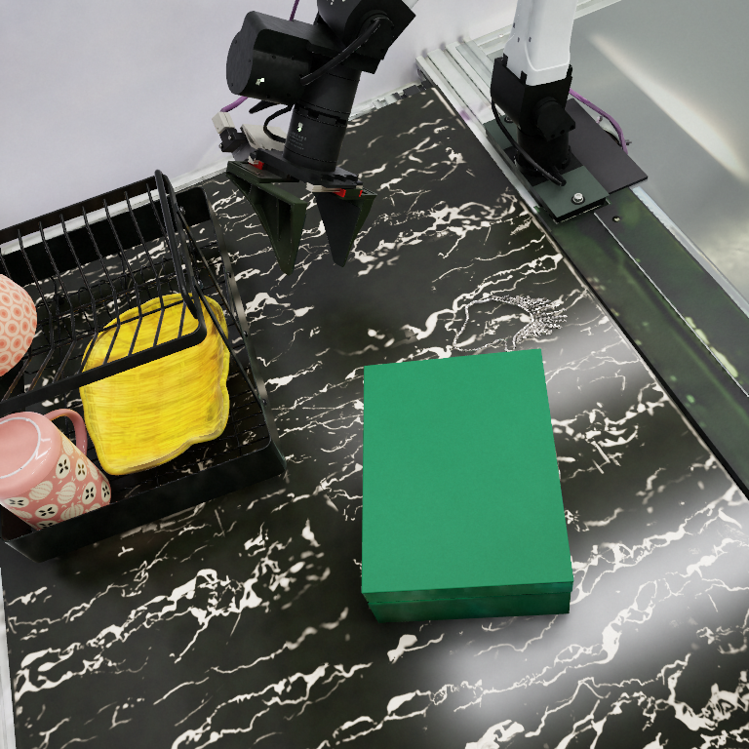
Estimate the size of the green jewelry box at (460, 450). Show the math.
Physical size ≈ 24.0 cm
Endpoints: (456, 357), (469, 618)
Size in the image = √((469 - 456)² + (618 - 357)²) = 261 px
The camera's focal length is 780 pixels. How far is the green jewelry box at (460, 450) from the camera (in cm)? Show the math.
Distance = focal length · physical size / size in the image = 780 · 24.0 / 261 = 71.7 cm
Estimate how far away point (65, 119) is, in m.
1.051
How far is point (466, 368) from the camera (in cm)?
74.9
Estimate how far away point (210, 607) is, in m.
0.756
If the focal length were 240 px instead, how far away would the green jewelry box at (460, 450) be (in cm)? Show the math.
Distance = focal length · physical size / size in the image = 240 · 24.0 / 261 = 22.1 cm
